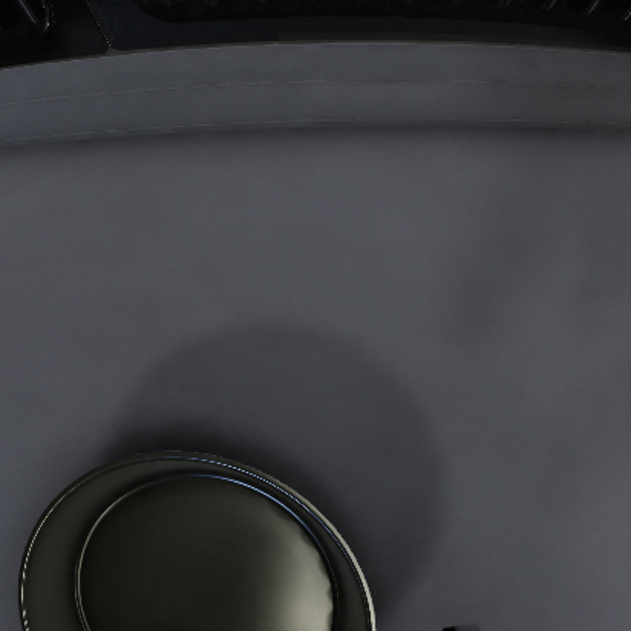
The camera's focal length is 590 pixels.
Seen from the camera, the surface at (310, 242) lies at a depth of 17.6cm.
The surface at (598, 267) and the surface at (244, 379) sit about 11.6cm from each other.
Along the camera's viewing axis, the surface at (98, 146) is 18.1cm out.
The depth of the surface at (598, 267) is 17.4cm.
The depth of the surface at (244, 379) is 17.0cm.
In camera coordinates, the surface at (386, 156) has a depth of 18.0cm.
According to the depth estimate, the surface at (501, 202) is 17.8cm from the camera.
